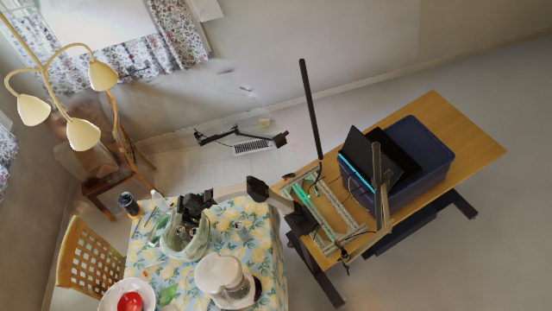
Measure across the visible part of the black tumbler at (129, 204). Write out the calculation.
Actual size ≈ 18.8 cm
Edges: (120, 194), (140, 216)
Apparent size = √((140 - 120)² + (216 - 194)²) = 30 px
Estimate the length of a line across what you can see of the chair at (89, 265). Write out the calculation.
Actual size ≈ 37.2 cm
Edges: (81, 292), (100, 235)
Apparent size = √((100 - 81)² + (292 - 235)²) = 60 px
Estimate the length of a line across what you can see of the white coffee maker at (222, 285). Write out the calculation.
Actual size ≈ 21.9 cm
Edges: (211, 297), (242, 266)
Apparent size = √((242 - 211)² + (297 - 266)²) = 44 px
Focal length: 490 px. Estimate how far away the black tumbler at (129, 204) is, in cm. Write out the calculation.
Distance = focal length · actual size / apparent size = 490 · 18.8 / 30 = 307.1 cm
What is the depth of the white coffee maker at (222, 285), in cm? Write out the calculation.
Distance = focal length · actual size / apparent size = 490 · 21.9 / 44 = 243.9 cm
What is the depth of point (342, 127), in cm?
404.0
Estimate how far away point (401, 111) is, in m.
2.987
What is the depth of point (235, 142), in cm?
416.8
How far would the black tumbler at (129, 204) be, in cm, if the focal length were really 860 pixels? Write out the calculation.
Distance = focal length · actual size / apparent size = 860 · 18.8 / 30 = 538.9 cm
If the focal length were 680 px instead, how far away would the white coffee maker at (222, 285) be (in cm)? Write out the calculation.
Distance = focal length · actual size / apparent size = 680 · 21.9 / 44 = 338.5 cm
